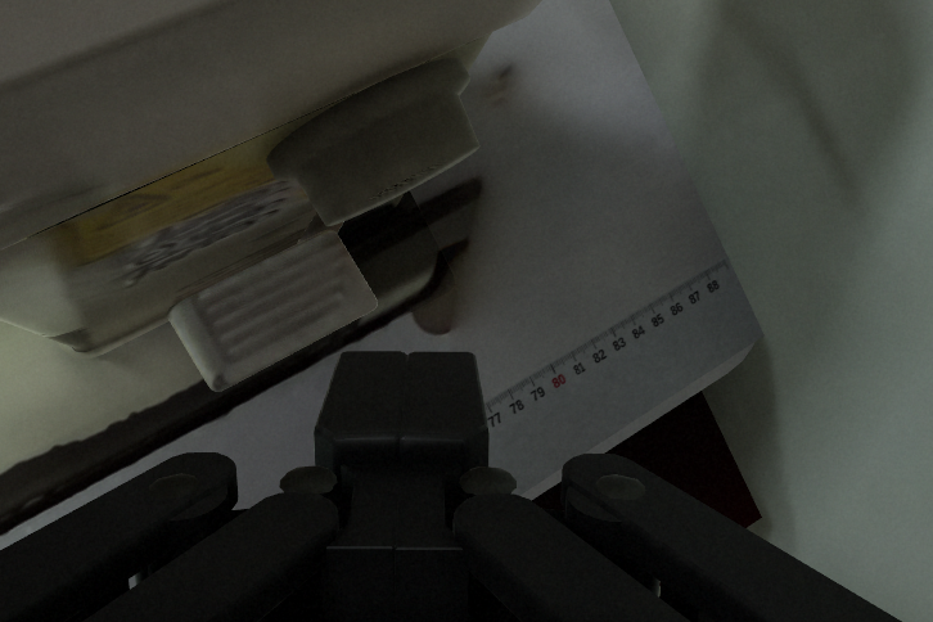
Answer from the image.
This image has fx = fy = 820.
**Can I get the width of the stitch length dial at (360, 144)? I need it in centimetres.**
4 cm

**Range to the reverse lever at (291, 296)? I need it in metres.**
0.22 m

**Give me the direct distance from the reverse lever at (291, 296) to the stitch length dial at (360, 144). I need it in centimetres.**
7 cm

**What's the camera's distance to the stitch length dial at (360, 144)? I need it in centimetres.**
16 cm

